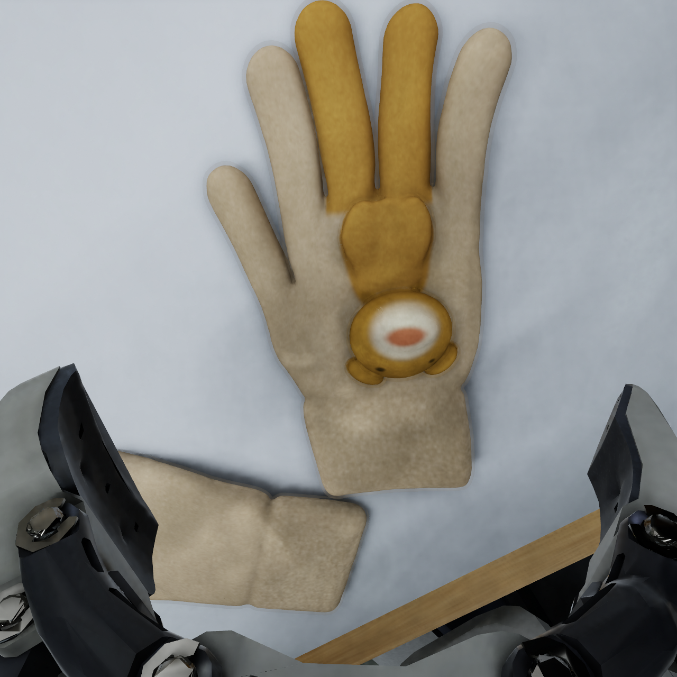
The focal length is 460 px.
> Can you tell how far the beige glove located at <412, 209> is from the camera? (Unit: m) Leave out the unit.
0.166
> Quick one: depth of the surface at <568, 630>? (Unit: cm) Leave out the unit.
5.7
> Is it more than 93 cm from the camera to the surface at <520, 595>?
no
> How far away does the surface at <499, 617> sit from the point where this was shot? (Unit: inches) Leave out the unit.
13.3
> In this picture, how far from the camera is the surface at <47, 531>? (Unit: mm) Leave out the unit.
69
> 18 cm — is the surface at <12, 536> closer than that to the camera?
yes
